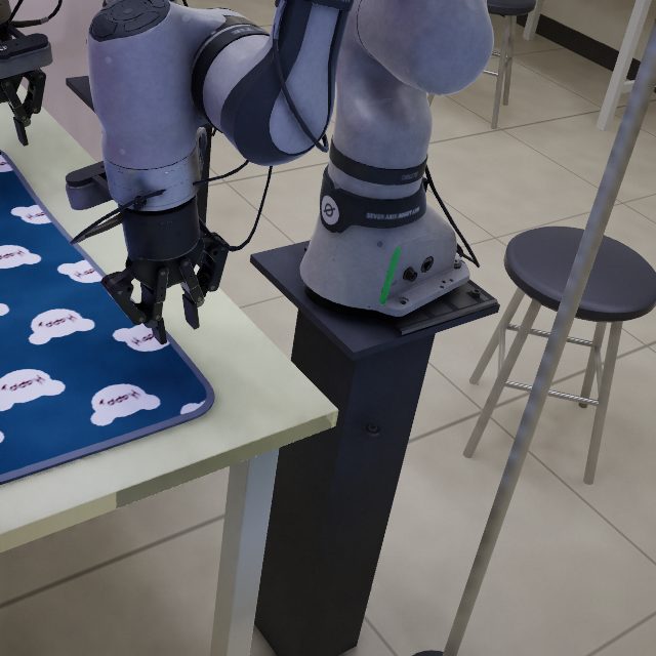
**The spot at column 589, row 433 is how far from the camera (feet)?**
7.4 feet

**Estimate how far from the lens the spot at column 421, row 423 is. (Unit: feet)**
7.2 feet

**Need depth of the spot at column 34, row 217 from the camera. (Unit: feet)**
4.1 feet

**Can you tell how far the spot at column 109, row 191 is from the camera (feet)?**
3.1 feet

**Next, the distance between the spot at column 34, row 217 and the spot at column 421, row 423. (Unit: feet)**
3.8 feet

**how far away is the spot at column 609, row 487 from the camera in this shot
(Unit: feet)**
6.9 feet

